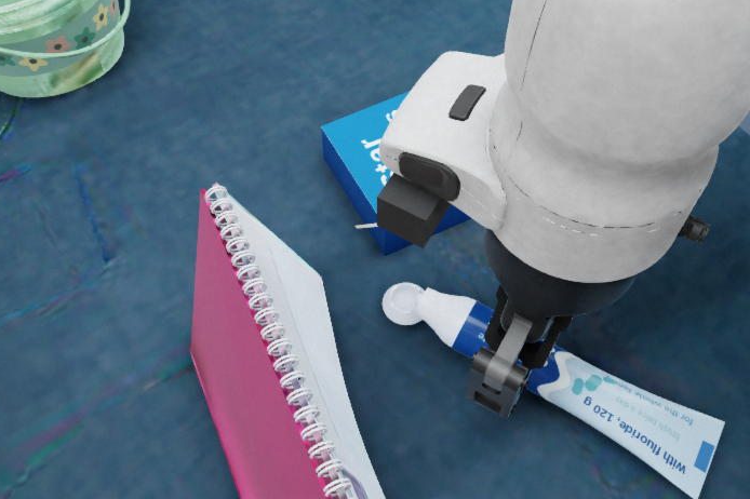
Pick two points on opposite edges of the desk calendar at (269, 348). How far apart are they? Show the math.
True size ≈ 9.1 cm
Edge pixels: (196, 370), (332, 331)
Size in the image = √((332 - 196)² + (370 - 331)²) = 141 px
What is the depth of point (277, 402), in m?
0.401
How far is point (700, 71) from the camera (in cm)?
25.6
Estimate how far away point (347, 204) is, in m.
0.630
